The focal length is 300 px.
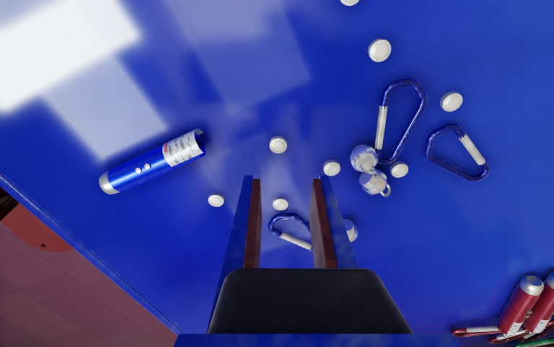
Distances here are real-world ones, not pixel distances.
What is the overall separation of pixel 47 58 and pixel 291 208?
13.8cm

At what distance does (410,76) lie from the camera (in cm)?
13.5

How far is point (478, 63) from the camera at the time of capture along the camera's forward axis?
131mm

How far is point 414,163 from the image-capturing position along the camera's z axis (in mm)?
161

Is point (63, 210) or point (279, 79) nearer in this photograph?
point (279, 79)

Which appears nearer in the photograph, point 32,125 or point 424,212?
point 32,125

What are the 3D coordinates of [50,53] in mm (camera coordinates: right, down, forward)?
(-97, -51, 128)

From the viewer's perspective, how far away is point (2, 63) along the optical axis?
0.131m

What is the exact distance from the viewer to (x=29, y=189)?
17.2 centimetres

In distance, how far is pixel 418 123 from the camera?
148 millimetres

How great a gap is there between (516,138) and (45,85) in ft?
0.752

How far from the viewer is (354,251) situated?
0.665 ft

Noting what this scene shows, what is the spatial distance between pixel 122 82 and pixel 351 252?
12.2 cm

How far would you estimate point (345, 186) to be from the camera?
170 mm

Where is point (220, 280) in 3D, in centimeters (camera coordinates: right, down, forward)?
(-1.5, 2.9, 8.2)

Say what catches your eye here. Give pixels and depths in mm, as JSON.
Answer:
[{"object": "end cap", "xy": [359, 159], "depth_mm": 148}, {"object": "blue carabiner clip", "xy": [431, 157], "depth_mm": 155}, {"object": "silver button battery", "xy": [450, 105], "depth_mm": 138}, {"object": "blue pen light", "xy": [116, 183], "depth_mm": 153}]

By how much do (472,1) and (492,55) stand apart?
2.6cm

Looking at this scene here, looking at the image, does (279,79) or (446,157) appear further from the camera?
(446,157)
